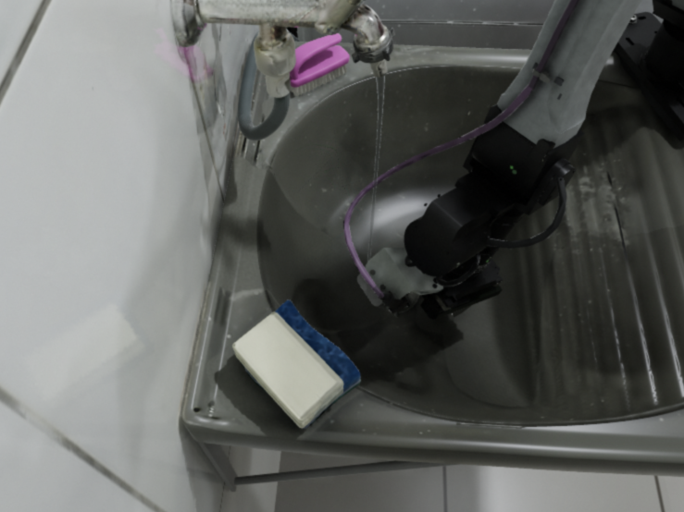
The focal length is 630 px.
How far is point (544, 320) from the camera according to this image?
2.399ft

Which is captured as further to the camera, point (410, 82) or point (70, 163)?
point (410, 82)

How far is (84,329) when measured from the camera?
34.2 centimetres

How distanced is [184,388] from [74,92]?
0.318 m

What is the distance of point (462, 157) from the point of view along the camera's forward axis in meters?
0.878

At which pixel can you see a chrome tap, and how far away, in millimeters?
(189, 15), 463 millimeters

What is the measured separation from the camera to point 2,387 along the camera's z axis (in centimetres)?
26.4

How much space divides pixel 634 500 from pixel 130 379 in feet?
4.222

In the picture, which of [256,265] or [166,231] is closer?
[166,231]

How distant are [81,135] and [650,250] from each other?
1.946 ft

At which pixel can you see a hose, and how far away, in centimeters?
(251, 134), 61.6 centimeters

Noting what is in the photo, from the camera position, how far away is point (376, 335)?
78.2 cm

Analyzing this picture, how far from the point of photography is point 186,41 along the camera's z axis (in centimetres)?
47.6

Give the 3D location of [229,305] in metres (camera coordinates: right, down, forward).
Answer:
(-0.111, 0.048, 0.616)

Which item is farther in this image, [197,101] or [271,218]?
[271,218]

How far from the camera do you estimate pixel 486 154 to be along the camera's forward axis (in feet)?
1.889

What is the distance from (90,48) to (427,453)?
416 mm

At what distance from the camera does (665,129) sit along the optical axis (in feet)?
2.462

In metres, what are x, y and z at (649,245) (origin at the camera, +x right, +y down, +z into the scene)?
(0.329, -0.012, 0.690)

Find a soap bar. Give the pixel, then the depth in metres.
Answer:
(302,378), 0.533 metres
